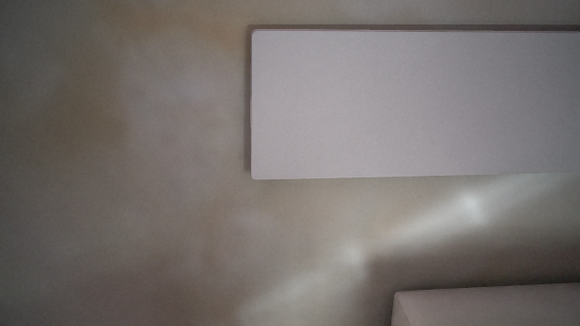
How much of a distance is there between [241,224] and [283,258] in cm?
1.1

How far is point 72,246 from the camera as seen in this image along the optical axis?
110 mm

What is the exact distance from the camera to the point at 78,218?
108 millimetres

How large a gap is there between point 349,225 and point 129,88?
0.047 m

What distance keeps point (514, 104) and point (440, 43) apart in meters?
0.018

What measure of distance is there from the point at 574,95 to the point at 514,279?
0.040 metres

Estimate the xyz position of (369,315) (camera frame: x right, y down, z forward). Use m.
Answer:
(0.016, 0.031, 0.123)

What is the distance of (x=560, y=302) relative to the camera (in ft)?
0.386

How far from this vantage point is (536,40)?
10.3cm

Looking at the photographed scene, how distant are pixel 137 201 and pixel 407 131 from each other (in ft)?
0.161

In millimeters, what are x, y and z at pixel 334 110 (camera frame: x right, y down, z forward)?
(8, -9, 104)

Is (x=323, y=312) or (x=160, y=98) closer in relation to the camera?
(x=160, y=98)

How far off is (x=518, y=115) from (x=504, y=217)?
0.022 meters

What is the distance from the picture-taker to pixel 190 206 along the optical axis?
0.359 feet

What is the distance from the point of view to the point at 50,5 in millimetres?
94

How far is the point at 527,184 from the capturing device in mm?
116

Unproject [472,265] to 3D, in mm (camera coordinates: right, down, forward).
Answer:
(36, 21, 122)

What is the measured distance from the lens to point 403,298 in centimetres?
11.8

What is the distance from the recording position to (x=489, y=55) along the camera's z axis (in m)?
0.103
